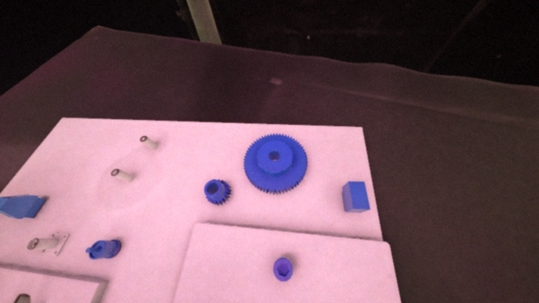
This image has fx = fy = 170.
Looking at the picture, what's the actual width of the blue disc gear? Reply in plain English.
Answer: The blue disc gear: about 6.1 centimeters.
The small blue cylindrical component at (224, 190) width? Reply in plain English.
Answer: I'd estimate 2.3 centimeters.
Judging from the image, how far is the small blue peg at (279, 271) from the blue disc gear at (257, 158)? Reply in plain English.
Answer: Somewhere around 8.6 centimeters.
